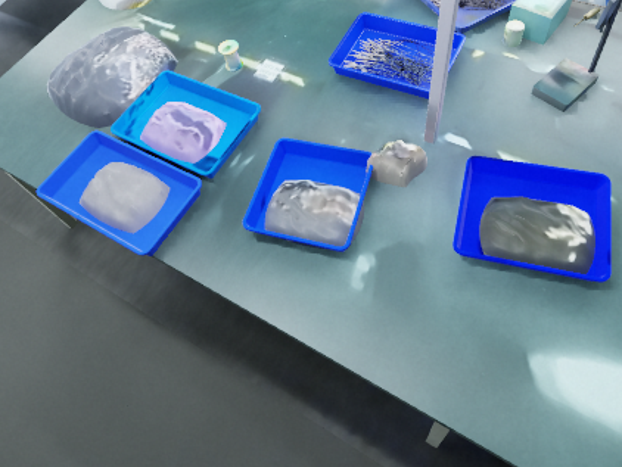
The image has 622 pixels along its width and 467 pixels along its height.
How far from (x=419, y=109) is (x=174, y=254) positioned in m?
0.83

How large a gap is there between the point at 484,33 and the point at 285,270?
102.4 cm

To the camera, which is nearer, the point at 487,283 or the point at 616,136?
the point at 487,283

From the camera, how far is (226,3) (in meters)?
1.85

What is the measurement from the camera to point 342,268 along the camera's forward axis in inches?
50.65

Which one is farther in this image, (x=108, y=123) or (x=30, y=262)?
(x=30, y=262)

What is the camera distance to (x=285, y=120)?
154.3 centimetres

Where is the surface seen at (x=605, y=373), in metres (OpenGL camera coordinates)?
(0.622, -0.294, -1.095)

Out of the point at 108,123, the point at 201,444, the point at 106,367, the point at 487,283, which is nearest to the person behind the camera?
the point at 487,283

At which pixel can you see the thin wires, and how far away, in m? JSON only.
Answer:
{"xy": [369, 55], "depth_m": 1.592}

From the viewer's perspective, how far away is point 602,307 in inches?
45.58

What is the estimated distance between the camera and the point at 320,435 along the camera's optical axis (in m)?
1.82

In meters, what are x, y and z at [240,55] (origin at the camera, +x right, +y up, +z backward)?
(-0.247, 0.626, -1.709)

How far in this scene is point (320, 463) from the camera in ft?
5.85

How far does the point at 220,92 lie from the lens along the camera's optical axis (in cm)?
156.9

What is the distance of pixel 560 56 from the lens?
1.51 meters

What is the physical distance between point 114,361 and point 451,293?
4.770 feet

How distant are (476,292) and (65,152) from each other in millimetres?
1321
